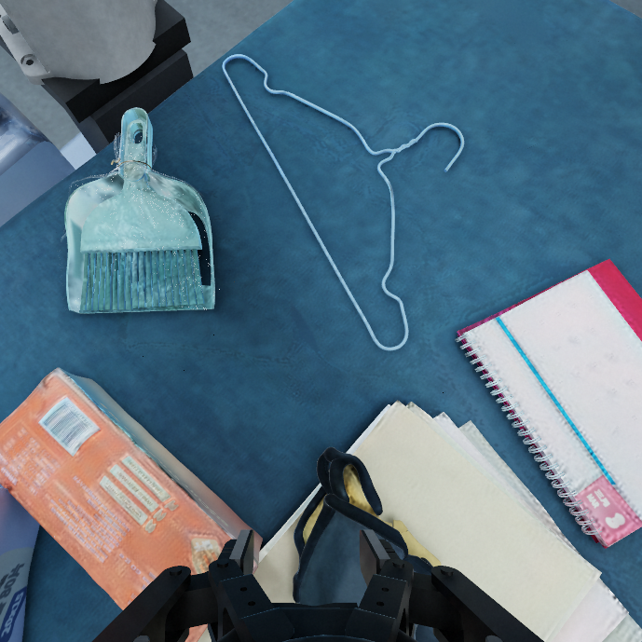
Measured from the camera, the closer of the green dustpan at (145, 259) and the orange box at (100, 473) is the orange box.
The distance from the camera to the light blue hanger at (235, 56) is 447 millimeters.
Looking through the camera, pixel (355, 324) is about 350 millimeters away.
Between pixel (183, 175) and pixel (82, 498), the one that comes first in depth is pixel (82, 498).
